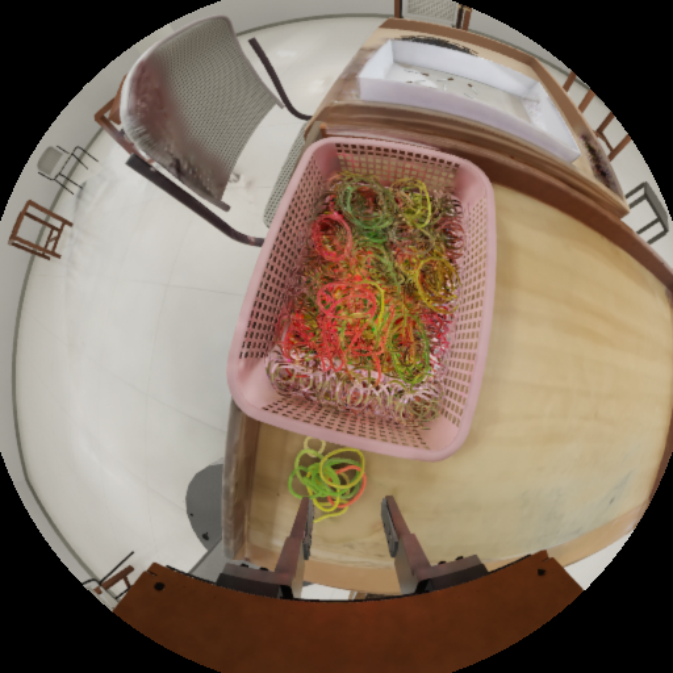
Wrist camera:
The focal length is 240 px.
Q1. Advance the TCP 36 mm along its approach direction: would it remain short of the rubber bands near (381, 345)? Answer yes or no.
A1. yes

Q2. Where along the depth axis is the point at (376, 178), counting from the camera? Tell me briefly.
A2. Looks like 190 mm.

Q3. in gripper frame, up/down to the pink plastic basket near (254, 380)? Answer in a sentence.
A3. Nudge it 74 mm up.

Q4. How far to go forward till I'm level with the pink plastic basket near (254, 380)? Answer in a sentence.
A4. I'd say 39 mm.

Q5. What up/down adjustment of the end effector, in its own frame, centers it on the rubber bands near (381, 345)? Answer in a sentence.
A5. Go 98 mm up.

